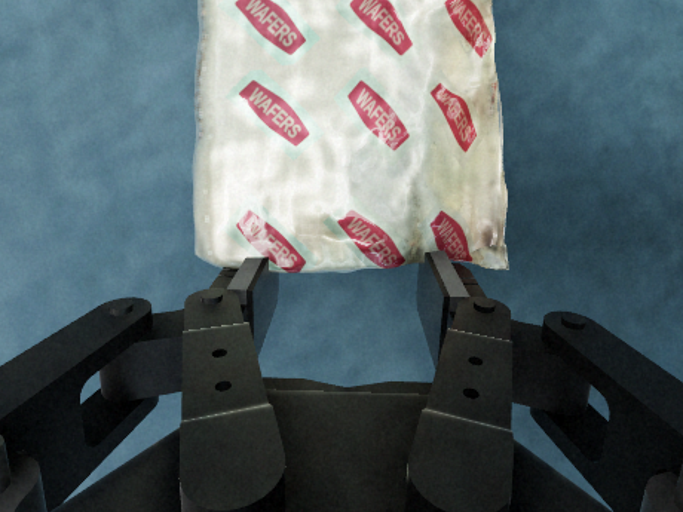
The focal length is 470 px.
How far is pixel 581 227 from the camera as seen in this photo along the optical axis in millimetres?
210

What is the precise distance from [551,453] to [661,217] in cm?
11.7

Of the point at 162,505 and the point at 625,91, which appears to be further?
the point at 625,91

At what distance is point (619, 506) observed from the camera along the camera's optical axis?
0.298 ft

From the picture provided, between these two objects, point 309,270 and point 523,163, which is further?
point 523,163

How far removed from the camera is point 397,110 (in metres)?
0.13

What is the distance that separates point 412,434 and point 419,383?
1.4 centimetres

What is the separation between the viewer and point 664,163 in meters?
0.20

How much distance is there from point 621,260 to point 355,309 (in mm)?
121

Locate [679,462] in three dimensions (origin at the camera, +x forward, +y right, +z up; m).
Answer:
(0.077, 0.052, -0.031)

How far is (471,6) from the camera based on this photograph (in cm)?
13.3

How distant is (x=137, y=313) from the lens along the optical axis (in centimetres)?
10.5

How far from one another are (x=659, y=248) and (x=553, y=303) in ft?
0.18

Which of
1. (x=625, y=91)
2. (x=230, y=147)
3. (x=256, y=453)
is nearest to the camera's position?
(x=256, y=453)

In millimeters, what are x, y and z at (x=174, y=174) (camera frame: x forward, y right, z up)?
(209, -75, 38)

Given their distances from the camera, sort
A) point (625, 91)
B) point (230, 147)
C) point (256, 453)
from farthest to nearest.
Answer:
1. point (625, 91)
2. point (230, 147)
3. point (256, 453)

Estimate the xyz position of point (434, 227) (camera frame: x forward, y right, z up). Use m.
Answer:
(0.143, 0.028, 0.010)

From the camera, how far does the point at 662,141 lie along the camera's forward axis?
204 millimetres

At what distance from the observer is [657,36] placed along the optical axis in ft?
0.65

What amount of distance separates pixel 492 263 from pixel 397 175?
4.1cm

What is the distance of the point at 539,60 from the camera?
0.655 feet

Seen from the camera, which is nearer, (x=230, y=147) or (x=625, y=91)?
(x=230, y=147)
